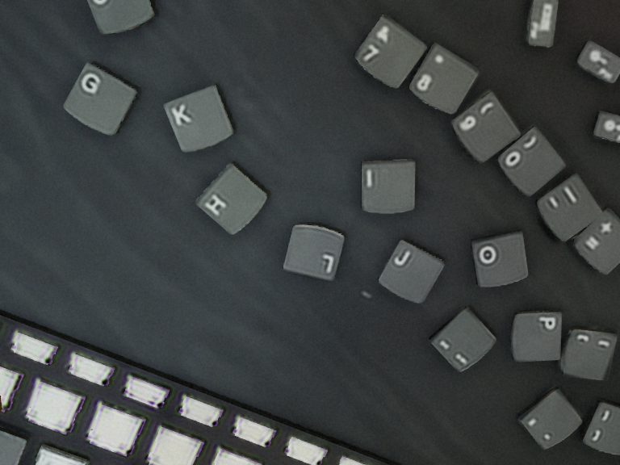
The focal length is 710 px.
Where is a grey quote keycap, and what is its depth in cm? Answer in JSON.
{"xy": [554, 425], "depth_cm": 21.9}
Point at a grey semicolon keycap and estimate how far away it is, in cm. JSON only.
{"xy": [455, 333], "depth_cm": 21.2}
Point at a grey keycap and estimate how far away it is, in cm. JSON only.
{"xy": [479, 127], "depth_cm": 20.0}
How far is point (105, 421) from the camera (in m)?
0.209
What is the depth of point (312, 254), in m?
0.204
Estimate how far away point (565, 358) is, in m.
0.215
